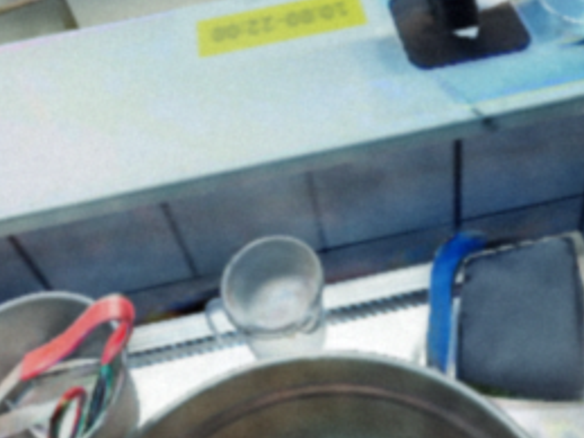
The z-distance from the camera to the grey folded cloth located at (512, 326) is 641 millimeters.
The depth of the clear measuring jug located at (255, 285) is 655 millimeters.
The surface at (377, 407) has a depth from the camera of 680 millimeters.
Looking through the camera, the surface at (120, 305) is about 563 millimeters away.
The surface at (181, 339) appears at a camera distance of 720 millimeters.
The surface at (458, 364) sits 626 millimeters from the camera.
The camera is separated from the surface at (246, 400) by 677 millimeters.
